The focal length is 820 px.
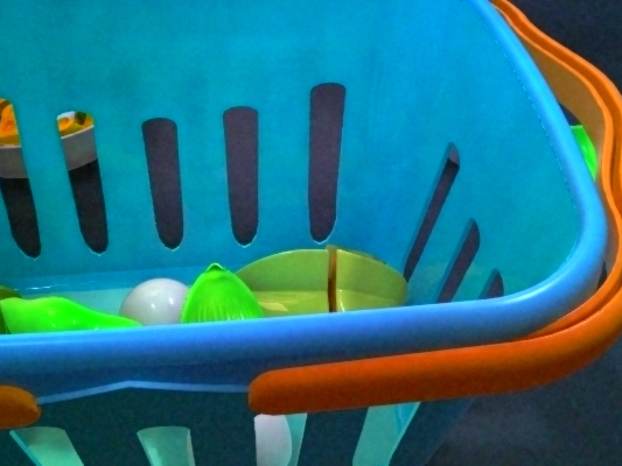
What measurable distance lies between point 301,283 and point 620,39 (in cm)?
33.0

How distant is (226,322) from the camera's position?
17.8 cm

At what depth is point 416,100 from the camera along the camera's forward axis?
0.325 m

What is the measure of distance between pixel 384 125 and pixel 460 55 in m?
0.049

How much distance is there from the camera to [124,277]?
0.363 m

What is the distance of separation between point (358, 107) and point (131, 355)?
0.187 m

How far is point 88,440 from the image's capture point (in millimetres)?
227

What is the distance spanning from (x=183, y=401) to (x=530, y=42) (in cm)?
16.8

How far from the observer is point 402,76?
32.4 centimetres

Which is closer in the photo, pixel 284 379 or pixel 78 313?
pixel 284 379

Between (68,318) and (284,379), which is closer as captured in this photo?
(284,379)

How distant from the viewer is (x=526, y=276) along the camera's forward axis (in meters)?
0.236

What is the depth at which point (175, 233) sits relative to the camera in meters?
0.391

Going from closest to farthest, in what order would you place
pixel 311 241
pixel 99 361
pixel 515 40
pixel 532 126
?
pixel 99 361, pixel 532 126, pixel 515 40, pixel 311 241

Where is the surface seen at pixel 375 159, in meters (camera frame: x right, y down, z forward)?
(0.027, -0.031, 0.345)

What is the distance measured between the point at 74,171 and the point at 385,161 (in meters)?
0.173

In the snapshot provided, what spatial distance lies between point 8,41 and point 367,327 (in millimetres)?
202

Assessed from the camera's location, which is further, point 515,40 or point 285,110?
point 285,110

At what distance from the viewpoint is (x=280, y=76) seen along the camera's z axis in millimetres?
325

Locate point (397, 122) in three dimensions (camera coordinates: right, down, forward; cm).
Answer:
(3.5, -4.5, 33.4)

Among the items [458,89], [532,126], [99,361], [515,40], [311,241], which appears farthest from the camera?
[311,241]

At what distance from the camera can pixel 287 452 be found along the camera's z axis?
0.959 ft

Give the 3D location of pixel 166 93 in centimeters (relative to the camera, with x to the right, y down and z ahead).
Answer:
(-5.7, -5.5, 32.4)
